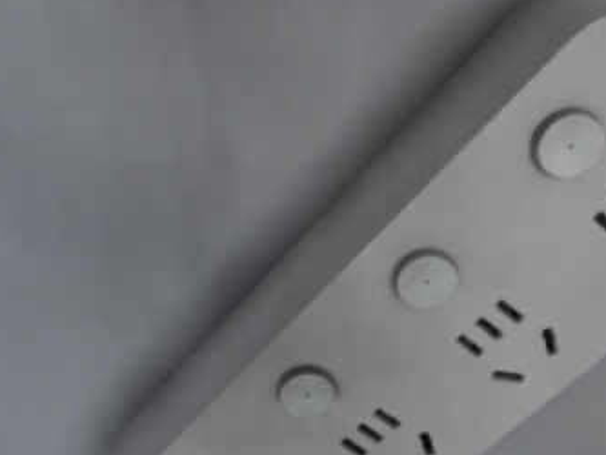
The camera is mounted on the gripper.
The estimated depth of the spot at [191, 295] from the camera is 18.5 cm.
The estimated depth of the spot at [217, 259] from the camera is 18.0 cm.
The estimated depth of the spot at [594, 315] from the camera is 15.9 cm.
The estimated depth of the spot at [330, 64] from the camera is 16.0 cm.
